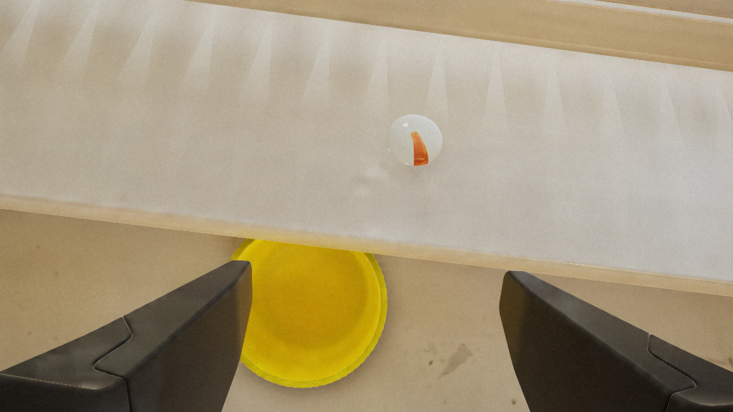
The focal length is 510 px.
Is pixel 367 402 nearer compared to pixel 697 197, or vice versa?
pixel 697 197

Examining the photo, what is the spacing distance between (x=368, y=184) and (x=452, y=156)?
29 mm

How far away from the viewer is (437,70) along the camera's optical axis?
0.177 m

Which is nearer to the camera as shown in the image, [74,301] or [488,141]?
[488,141]

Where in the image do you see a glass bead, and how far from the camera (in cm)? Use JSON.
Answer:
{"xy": [409, 144], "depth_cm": 15.7}

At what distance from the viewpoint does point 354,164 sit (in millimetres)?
162

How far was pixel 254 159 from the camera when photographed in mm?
160

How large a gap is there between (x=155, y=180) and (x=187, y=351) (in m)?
0.093

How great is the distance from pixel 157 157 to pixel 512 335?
0.384 feet

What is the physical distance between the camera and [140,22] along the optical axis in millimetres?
177

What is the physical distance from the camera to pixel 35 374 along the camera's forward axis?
58 mm

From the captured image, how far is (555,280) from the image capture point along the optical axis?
228mm

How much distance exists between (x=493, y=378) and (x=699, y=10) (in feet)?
0.504

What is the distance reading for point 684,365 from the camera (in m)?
0.069

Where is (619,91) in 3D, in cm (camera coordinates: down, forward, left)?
(-4.0, 17.9, -8.9)

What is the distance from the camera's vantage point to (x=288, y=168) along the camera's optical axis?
0.160m

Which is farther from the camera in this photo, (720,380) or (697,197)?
(697,197)

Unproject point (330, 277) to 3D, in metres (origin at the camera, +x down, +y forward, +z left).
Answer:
(0.030, 0.208, 0.015)
